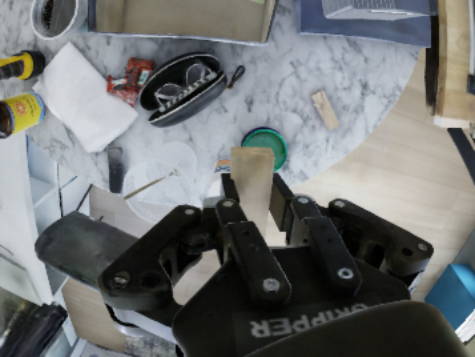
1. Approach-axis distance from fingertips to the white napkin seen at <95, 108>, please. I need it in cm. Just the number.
37.9
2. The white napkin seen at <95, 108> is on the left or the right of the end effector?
left
